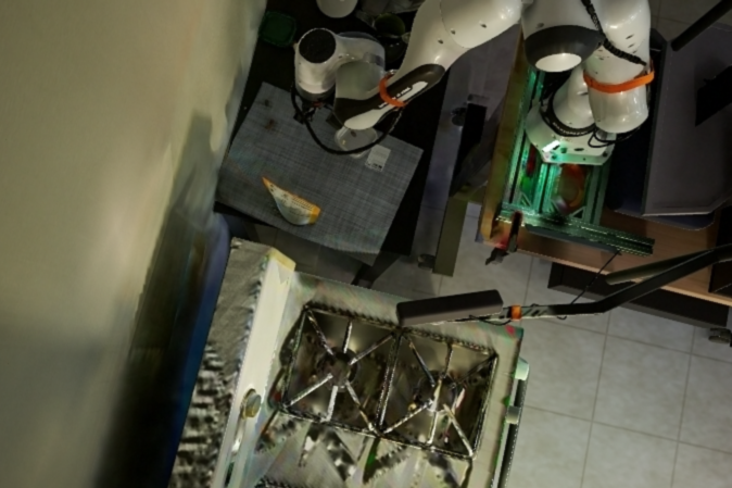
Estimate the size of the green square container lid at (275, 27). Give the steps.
True size ≈ 9.7 cm
Opposite edges: (260, 21), (295, 35)
Size in the image = sqrt((295 - 260)^2 + (35 - 21)^2) = 38 px
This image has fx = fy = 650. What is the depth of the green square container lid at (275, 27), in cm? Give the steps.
Distance from the camera = focal length * true size / size in the image = 650 * 9.7 / 38 = 165.9 cm
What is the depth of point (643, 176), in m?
1.570
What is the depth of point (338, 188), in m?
1.624
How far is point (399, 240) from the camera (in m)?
1.610
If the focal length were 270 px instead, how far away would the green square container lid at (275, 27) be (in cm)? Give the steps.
Distance from the camera = focal length * true size / size in the image = 270 * 9.7 / 38 = 68.9 cm
